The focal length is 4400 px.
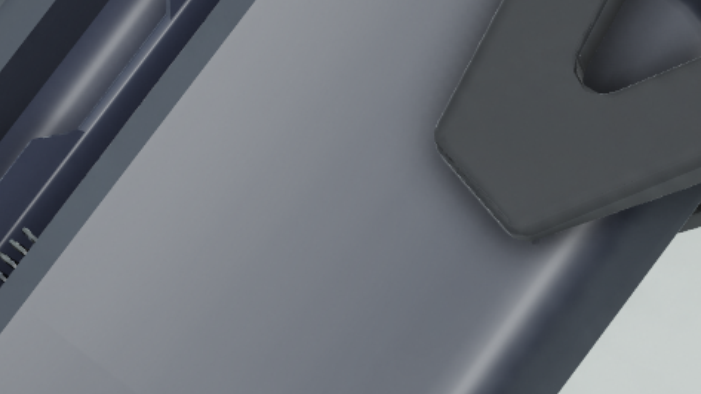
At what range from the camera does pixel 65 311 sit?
1.428ft

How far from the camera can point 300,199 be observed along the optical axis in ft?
1.435

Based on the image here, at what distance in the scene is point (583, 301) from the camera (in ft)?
1.426

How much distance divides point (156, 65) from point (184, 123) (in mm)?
19

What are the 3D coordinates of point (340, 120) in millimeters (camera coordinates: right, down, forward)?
(-1, -8, 439)

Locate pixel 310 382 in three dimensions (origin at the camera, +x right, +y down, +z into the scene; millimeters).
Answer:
(-4, 18, 433)

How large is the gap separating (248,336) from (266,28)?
31 millimetres

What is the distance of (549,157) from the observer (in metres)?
0.430

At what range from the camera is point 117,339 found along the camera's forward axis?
43.5cm

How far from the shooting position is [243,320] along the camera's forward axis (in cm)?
43.5

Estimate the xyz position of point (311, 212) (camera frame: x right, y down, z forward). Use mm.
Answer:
(-4, 2, 437)

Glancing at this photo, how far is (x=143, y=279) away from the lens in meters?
0.436

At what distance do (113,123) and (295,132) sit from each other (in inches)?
0.99

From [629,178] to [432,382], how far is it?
0.092 feet

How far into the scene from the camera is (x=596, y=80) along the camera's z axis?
437 millimetres

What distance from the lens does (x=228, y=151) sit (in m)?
0.438

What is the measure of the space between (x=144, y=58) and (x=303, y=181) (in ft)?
0.089
